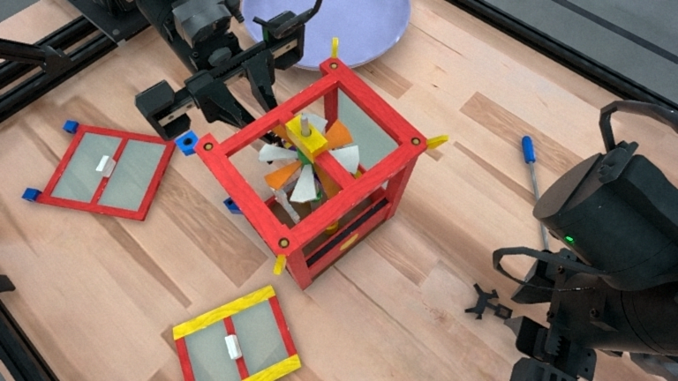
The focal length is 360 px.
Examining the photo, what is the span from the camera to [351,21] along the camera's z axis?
0.568m

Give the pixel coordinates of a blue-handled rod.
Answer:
(527,145)

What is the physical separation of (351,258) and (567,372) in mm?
222

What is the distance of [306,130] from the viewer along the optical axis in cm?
27.1

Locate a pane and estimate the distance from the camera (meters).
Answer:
[248, 347], 0.373 meters

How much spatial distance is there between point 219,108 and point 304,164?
0.124 metres

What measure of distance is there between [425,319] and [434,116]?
270mm

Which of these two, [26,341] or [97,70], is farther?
[97,70]

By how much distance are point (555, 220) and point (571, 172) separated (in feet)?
0.157

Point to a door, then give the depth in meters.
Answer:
[120,175], 0.454 meters

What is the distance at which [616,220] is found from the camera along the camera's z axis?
0.189 metres

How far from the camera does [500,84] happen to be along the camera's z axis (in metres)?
0.526

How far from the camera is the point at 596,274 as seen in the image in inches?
8.19

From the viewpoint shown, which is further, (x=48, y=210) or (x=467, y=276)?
(x=48, y=210)

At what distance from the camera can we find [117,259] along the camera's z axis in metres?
0.414

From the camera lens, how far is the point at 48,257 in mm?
415

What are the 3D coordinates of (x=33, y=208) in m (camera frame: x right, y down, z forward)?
(-0.373, 0.022, 0.439)

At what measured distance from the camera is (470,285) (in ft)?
1.330

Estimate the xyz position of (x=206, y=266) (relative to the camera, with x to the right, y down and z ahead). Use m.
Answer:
(-0.152, 0.087, 0.412)

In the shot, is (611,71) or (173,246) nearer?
(173,246)
